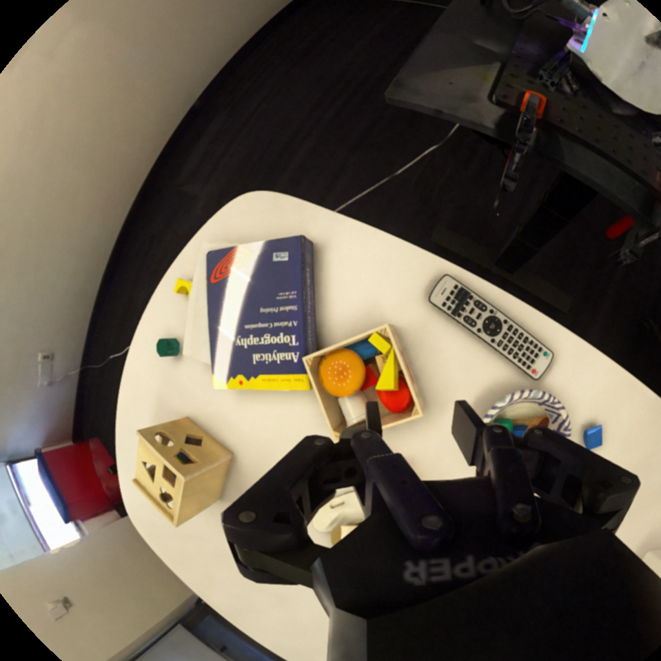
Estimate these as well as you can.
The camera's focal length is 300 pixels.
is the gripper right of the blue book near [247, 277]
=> yes
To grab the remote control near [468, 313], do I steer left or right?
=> right
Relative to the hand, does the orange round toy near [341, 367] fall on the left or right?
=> left
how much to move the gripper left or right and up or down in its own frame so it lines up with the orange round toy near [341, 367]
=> left: 5.9 cm, down: 4.5 cm
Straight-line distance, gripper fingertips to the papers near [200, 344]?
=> about 44.7 cm
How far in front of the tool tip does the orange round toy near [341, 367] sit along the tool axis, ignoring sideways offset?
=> about 24.7 cm
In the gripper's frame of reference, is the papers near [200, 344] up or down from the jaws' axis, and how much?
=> down: 3.0 cm
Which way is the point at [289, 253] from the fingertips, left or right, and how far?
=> left: 14.3 cm
